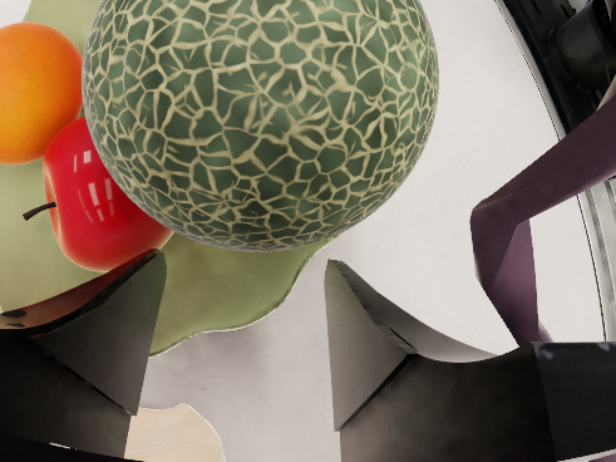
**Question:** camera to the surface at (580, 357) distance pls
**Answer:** Approx. 3.7 centimetres

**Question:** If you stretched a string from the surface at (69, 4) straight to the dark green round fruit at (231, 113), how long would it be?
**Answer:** Approx. 19.8 centimetres

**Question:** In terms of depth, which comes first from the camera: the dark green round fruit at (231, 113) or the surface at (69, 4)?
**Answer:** The dark green round fruit at (231, 113)

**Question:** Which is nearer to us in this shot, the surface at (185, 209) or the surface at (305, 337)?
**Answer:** The surface at (185, 209)

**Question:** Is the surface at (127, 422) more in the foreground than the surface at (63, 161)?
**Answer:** Yes

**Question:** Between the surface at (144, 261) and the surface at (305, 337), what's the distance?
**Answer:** Approx. 12.4 centimetres

